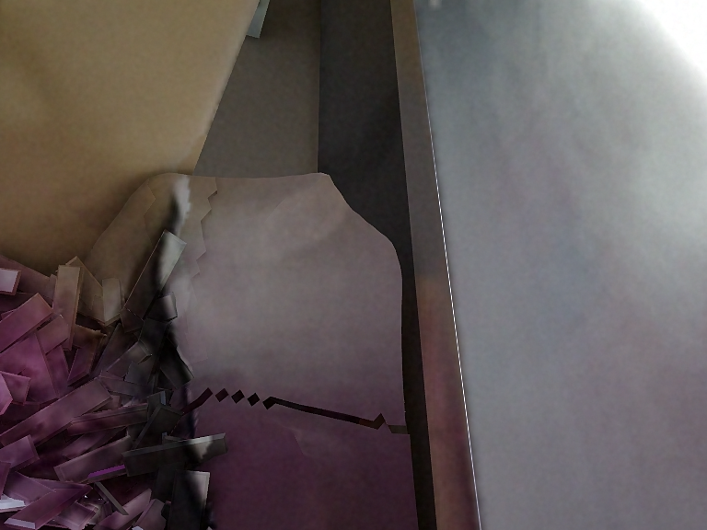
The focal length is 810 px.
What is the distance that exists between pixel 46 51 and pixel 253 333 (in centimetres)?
9.6

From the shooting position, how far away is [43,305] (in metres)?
0.222

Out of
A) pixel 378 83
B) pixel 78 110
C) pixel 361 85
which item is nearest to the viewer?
pixel 78 110

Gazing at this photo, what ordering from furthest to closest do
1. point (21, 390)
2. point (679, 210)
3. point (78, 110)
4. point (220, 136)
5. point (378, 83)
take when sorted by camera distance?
1. point (220, 136)
2. point (378, 83)
3. point (679, 210)
4. point (78, 110)
5. point (21, 390)

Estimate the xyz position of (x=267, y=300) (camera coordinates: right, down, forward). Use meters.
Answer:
(-0.024, 0.010, 0.229)

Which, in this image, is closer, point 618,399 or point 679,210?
point 618,399

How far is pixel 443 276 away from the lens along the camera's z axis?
0.230 meters

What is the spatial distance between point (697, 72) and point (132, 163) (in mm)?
259

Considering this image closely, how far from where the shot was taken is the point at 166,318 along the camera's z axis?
225mm

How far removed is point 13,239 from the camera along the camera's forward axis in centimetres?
24.3

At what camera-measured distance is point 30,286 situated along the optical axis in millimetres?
243

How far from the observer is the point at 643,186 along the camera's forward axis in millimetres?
289

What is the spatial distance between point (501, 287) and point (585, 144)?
9.2 cm

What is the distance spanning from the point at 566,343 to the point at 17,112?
6.54 inches

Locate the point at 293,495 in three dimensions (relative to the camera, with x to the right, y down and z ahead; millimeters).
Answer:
(-13, 52, 181)

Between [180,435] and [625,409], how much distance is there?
0.116 meters

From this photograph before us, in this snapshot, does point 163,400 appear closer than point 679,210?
Yes

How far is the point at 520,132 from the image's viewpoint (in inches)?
11.31

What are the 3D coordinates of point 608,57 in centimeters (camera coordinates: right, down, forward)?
(10.9, -8.9, 34.7)

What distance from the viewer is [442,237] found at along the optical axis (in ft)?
0.782

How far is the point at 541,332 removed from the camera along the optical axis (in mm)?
224

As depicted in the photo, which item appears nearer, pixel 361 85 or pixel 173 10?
pixel 173 10

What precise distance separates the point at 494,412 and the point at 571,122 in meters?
0.143
